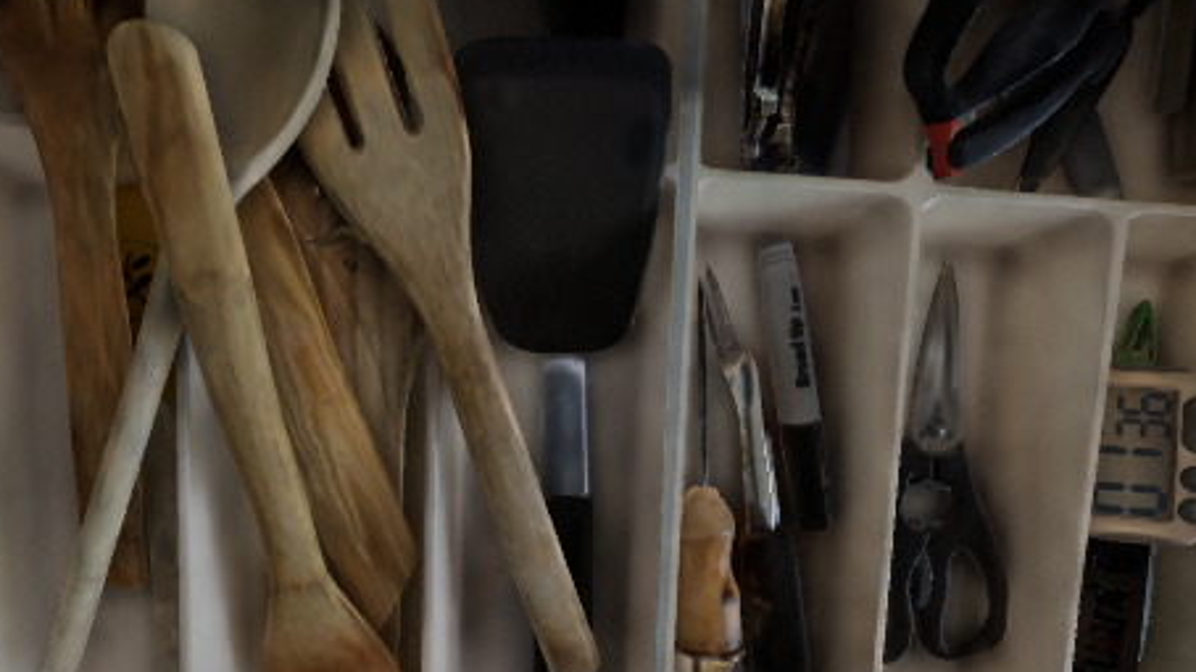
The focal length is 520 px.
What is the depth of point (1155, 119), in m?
0.262
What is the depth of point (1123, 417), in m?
0.249
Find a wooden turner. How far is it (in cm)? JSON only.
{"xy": [164, 90], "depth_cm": 15.3}
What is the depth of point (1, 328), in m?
0.214
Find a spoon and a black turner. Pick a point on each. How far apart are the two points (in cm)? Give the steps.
Spoon: at (238, 17), depth ≈ 16.4 cm
Black turner: at (572, 135), depth ≈ 18.7 cm
Difference in the image plane ≈ 10.9 cm
Depth difference = 18.7 − 16.4 = 2.3 cm
Straight-line distance = √(difference in the image plane² + depth difference²) = √(10.9² + 2.3²) = 11.1 cm
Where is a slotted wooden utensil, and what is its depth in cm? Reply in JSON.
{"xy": [430, 241], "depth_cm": 18.1}
